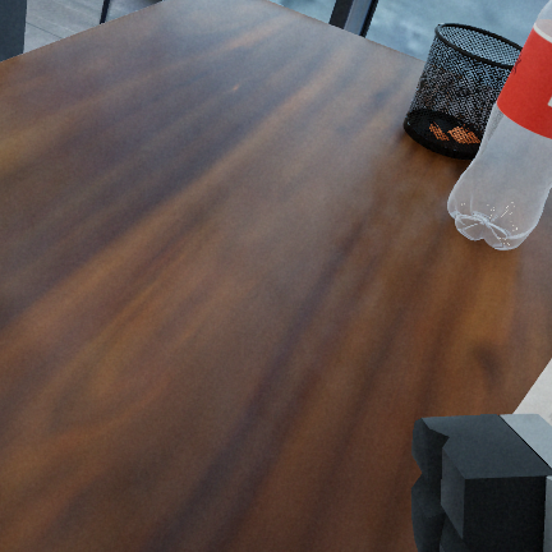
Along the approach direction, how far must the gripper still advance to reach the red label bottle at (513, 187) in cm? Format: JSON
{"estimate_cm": 38.5}

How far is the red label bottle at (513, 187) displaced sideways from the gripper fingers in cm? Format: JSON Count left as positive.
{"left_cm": -21.6}

